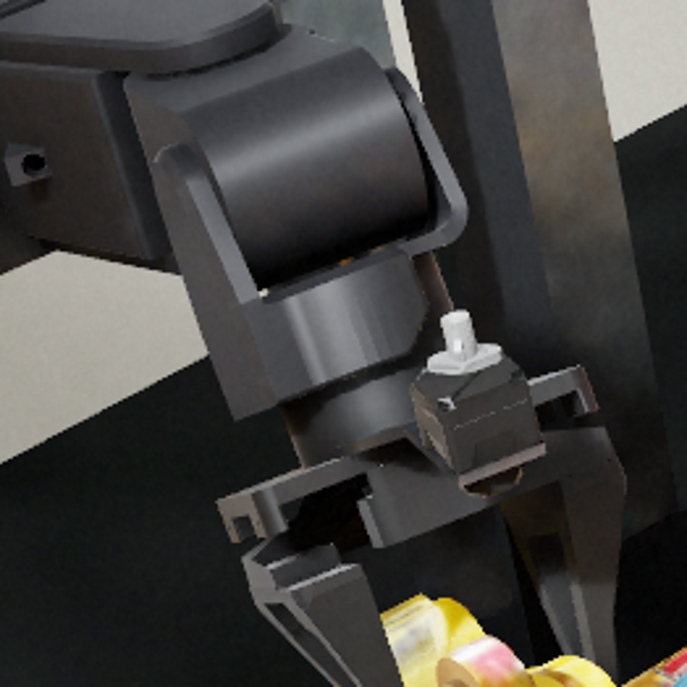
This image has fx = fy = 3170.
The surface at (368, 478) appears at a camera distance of 87.4cm.
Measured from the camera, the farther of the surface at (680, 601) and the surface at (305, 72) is the surface at (680, 601).
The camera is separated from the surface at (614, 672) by 90.4cm.
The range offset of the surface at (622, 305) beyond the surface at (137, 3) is 38.1cm.
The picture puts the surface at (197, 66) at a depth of 93.4cm.
